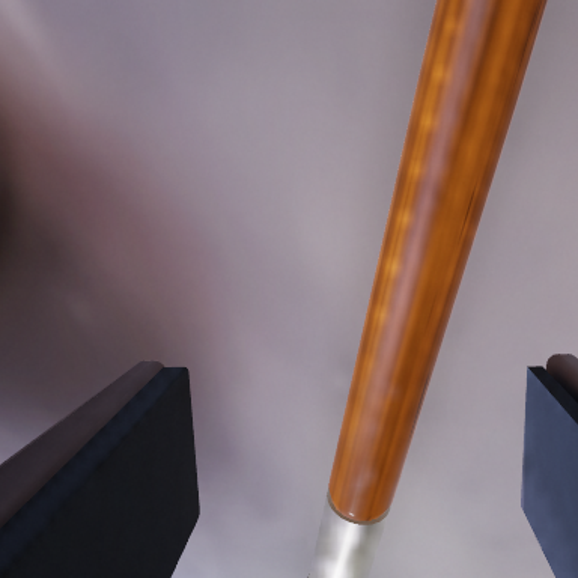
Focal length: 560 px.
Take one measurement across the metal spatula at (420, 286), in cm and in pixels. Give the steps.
True size ~ 2.1 cm
Edges: (374, 273), (457, 298)
Size in the image = sqrt((457 - 374)**2 + (298 - 273)**2) = 87 px
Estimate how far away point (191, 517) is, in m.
0.073
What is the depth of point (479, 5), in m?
0.103
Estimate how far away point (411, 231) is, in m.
0.123
